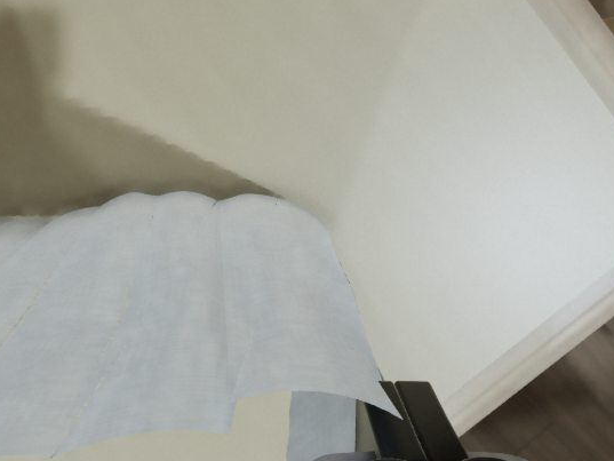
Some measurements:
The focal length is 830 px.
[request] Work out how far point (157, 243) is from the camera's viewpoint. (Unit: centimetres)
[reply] 28.9 cm.
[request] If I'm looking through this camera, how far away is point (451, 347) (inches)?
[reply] 17.1 in.
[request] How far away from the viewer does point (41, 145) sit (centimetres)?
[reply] 39.7 cm.
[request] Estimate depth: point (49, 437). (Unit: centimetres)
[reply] 14.1 cm.
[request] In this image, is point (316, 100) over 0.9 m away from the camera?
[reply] No.
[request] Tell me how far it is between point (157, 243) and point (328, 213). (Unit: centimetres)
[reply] 14.2 cm.
